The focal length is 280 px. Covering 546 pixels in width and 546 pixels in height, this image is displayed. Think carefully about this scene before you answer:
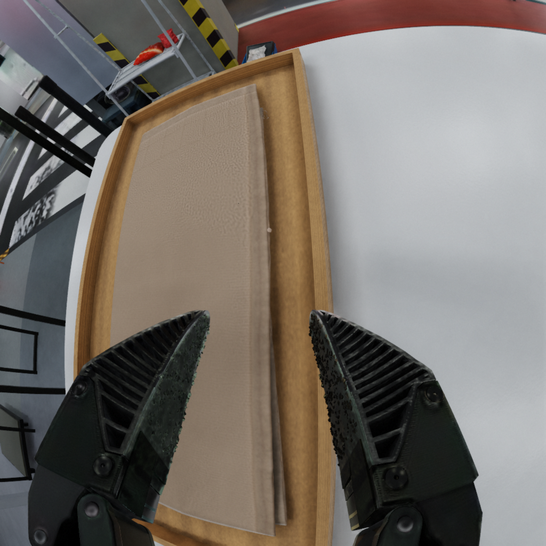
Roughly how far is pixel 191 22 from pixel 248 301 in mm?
1939

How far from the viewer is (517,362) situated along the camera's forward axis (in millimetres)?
133

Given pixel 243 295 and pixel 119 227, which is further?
pixel 119 227

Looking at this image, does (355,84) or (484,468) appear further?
(355,84)

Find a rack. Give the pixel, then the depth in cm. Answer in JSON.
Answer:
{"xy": [125, 75], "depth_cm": 129.3}

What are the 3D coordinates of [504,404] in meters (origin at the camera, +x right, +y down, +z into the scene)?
(0.156, 0.089, 0.129)

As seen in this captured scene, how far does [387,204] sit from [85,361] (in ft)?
1.06

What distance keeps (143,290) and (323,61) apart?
0.32 metres

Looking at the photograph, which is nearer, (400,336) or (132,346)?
(132,346)

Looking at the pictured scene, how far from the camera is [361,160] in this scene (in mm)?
211

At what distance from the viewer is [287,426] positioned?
170 millimetres

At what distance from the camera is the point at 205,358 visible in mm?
188

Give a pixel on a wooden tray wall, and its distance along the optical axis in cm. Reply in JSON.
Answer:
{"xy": [323, 288], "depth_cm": 17.0}

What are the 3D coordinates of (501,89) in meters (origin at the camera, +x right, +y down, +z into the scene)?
(0.237, -0.191, 0.177)

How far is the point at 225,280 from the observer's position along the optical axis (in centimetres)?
20.2

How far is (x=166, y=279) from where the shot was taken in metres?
0.22

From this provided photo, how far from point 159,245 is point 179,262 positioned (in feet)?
0.11

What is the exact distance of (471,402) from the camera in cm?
13.9

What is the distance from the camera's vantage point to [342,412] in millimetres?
70
